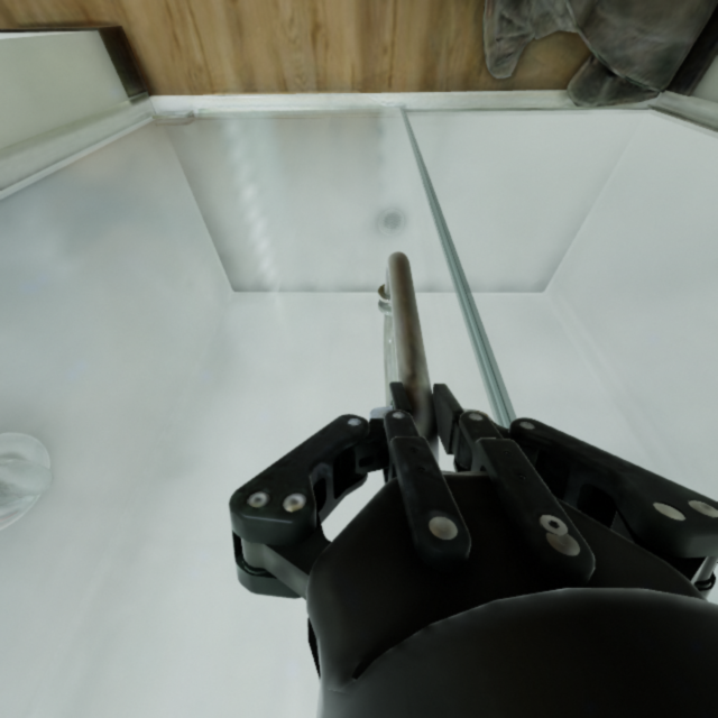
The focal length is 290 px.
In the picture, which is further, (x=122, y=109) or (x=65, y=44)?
(x=122, y=109)

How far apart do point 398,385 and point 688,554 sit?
4.31 inches

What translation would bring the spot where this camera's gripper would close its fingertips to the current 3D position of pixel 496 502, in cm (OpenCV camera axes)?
(0.5, 1.7, -8.7)

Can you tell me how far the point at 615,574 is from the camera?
6.2cm

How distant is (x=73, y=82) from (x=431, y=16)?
2.914 feet

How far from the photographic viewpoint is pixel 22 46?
57.4 cm

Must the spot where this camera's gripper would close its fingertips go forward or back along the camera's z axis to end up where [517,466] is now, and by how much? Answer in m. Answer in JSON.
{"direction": "back", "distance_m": 0.082}

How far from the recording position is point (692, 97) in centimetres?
78.8

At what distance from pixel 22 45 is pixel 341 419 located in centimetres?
101.5

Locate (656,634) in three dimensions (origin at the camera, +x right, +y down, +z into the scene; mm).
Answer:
(29, 27, 29)

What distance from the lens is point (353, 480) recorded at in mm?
118

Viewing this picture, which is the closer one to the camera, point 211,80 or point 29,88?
point 29,88

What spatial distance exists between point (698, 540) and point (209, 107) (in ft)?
4.272

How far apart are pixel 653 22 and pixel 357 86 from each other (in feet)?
2.442

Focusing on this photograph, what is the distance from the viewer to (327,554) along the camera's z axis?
6.7 cm

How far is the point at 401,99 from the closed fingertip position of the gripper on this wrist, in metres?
1.089

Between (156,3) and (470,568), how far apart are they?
131.7 cm

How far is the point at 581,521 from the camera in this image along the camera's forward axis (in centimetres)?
7.6

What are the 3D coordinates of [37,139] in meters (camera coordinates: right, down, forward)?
(-0.654, -0.446, 0.600)

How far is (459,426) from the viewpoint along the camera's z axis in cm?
12.6

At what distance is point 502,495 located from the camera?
0.262 feet

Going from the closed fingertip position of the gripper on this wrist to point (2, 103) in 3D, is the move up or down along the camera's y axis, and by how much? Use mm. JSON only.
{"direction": "up", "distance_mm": 493}

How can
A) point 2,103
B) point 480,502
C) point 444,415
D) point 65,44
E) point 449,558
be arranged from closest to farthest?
1. point 449,558
2. point 480,502
3. point 444,415
4. point 2,103
5. point 65,44

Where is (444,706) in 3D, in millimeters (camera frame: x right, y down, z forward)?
(9, 34, 29)

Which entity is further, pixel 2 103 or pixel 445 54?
pixel 445 54

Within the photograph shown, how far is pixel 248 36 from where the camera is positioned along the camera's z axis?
0.807 meters

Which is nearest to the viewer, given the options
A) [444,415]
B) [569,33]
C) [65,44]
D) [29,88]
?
[444,415]
